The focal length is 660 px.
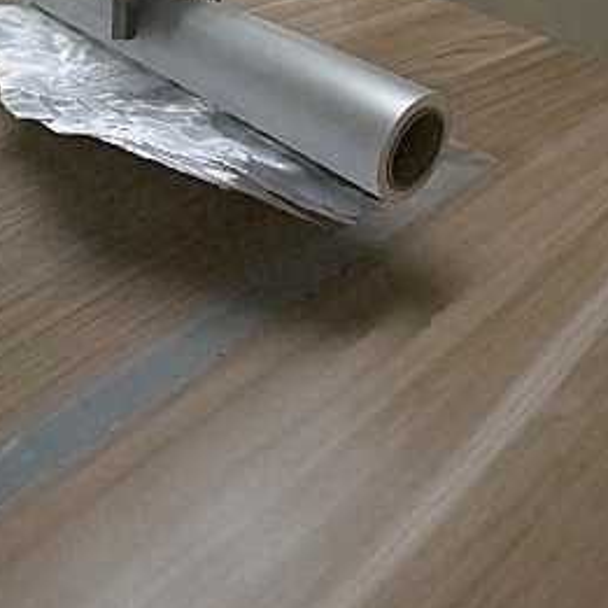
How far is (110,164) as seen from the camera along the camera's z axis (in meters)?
0.309

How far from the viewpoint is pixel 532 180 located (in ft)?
1.019

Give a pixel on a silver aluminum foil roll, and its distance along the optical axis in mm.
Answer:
[194, 99], 278 mm

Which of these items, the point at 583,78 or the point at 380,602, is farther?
the point at 583,78

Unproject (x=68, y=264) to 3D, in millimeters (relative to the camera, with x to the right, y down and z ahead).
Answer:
(-96, -14, 256)

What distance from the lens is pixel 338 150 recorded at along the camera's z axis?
219 mm

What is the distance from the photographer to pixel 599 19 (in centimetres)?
142.3

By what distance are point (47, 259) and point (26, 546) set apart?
0.125 metres

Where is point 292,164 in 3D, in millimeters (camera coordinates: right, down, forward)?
(-5, -53, 245)

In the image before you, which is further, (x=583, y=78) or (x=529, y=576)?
(x=583, y=78)

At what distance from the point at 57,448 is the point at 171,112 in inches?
5.75

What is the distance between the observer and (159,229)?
10.79 inches

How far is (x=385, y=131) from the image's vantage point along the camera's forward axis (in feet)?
0.671

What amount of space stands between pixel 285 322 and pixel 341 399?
0.039 metres

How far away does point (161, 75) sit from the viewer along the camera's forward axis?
29.5 cm

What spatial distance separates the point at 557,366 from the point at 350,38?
0.994 feet

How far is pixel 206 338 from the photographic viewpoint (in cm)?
23.1
